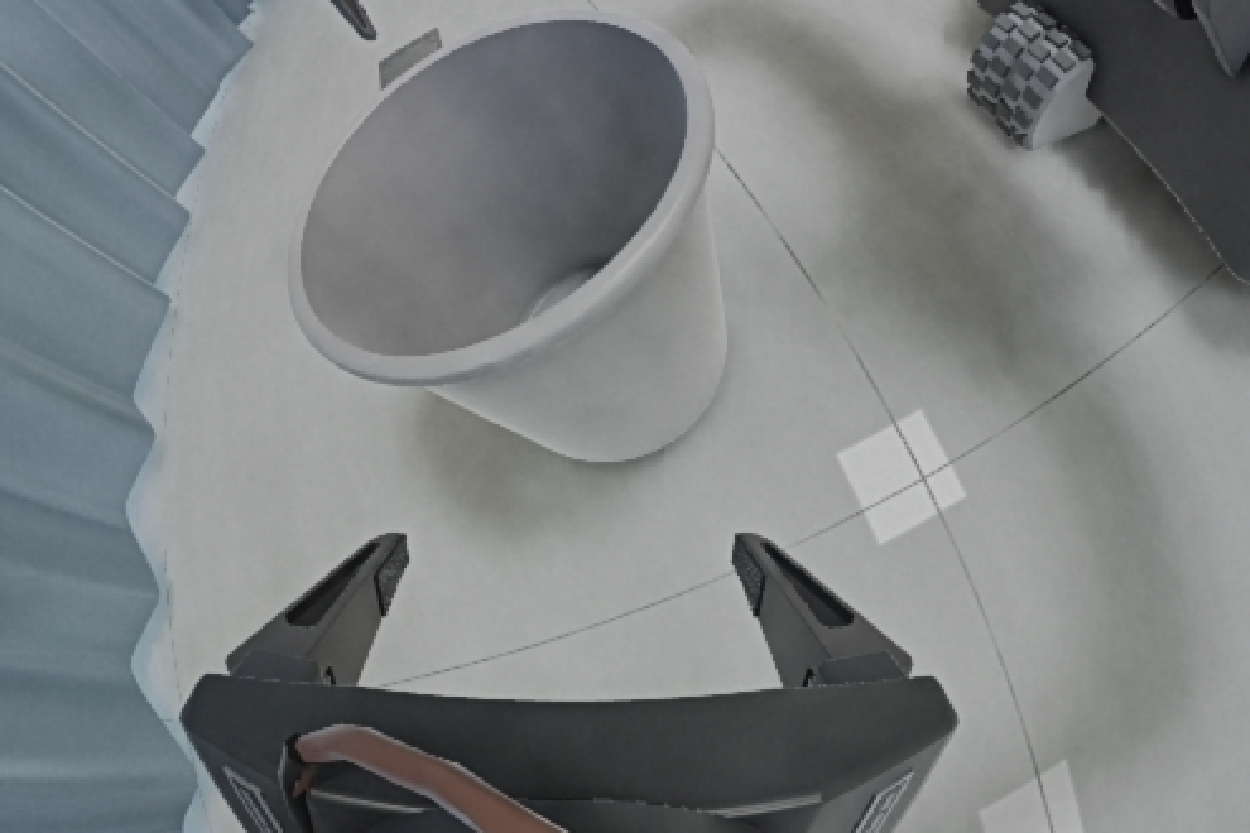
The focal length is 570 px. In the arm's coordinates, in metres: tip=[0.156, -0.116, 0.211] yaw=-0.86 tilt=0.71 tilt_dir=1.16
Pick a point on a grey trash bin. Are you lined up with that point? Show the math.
Grey trash bin: at (445, 195)
Going straight down, the gripper lands at: (698, 578)
Offset right in the picture ≈ -0.132 m
Offset up in the picture ≈ 0.248 m
Picture right, in the arm's axes = (cos(yaw), sin(yaw)) = (cos(-0.86), sin(-0.86)) = (0.652, -0.758)
Picture up, in the arm's axes = (-sin(yaw), cos(yaw)) = (0.758, 0.652)
Move = offset right · picture right + offset up · picture up = -0.132 · (0.652, -0.758) + 0.248 · (0.758, 0.652) = (0.102, 0.262) m
Target = tip + move = (0.156, -0.116) + (0.102, 0.262) = (0.258, 0.146) m
Length of the move = √(0.102² + 0.262²) = 0.281 m
Lined up (within 0.02 m)? 0.281 ≥ 0.02, so no
